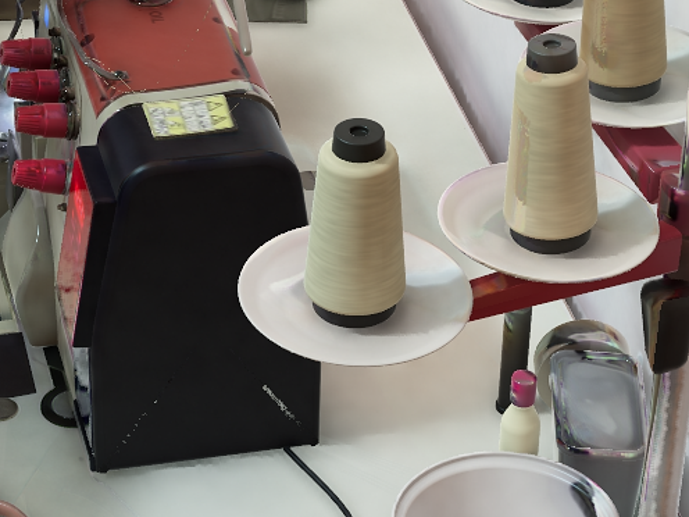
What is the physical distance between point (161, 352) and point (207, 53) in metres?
0.204

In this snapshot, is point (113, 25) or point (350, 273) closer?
point (350, 273)

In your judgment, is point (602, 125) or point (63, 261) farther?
point (63, 261)

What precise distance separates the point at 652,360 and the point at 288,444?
12.76 inches

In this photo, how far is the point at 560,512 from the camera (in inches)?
65.66

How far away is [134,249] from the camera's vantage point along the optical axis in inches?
64.59

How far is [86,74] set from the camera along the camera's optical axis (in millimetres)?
1719

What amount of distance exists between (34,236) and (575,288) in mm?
484

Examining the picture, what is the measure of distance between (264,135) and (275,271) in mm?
225

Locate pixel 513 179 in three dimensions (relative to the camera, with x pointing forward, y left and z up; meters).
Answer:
(1.459, -0.096, 0.044)

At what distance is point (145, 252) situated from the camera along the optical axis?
5.394 feet

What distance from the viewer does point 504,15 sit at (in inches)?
64.33

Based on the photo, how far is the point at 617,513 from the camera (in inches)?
64.08

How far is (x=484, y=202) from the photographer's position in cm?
151.1

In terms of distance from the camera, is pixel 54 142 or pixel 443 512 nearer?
pixel 443 512

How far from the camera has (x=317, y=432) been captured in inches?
69.61

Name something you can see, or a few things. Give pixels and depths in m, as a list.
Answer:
- cream thread cone (554, 181): 1.444 m
- beige thread cone (372, 268): 1.385 m
- small bottle (518, 430): 1.665 m

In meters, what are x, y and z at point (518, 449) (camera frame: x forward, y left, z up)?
(1.673, -0.113, -0.124)
